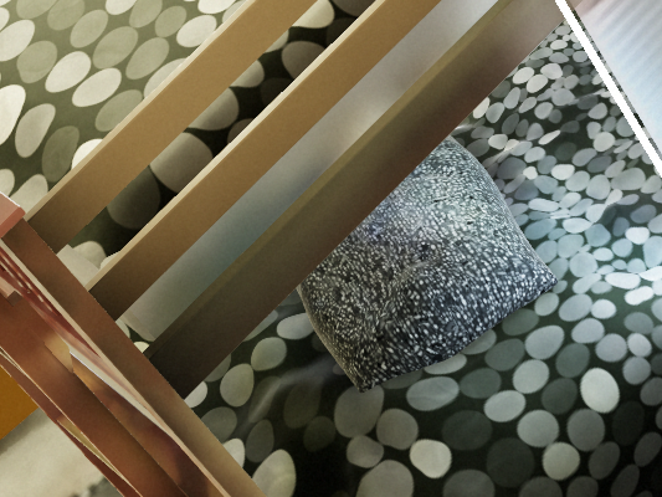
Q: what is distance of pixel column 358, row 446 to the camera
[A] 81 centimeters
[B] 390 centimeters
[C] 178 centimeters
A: B
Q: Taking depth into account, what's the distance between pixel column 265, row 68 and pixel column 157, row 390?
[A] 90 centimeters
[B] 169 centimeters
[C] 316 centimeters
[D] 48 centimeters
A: D
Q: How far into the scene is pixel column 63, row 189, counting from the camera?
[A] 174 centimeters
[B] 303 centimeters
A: B
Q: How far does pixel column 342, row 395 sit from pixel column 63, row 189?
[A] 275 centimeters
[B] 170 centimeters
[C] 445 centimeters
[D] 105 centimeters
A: D
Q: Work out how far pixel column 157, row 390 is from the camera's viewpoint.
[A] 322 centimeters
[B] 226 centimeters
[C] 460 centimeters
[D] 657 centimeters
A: A
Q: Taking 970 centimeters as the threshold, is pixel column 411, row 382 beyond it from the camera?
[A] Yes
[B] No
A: B
